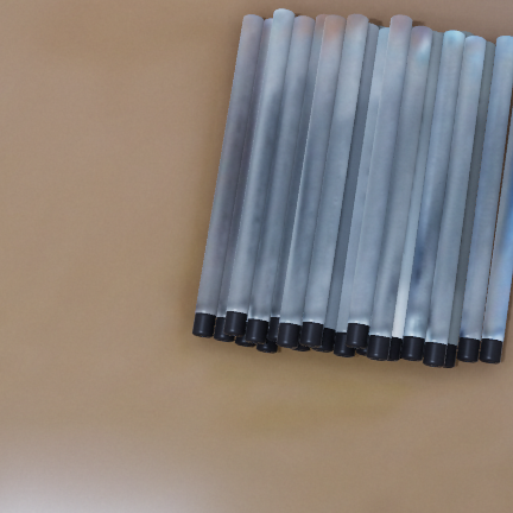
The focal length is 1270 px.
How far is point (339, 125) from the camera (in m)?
0.54
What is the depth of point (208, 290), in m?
0.55
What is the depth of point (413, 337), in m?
0.53
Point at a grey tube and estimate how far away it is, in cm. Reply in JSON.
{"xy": [277, 191], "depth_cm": 54.6}
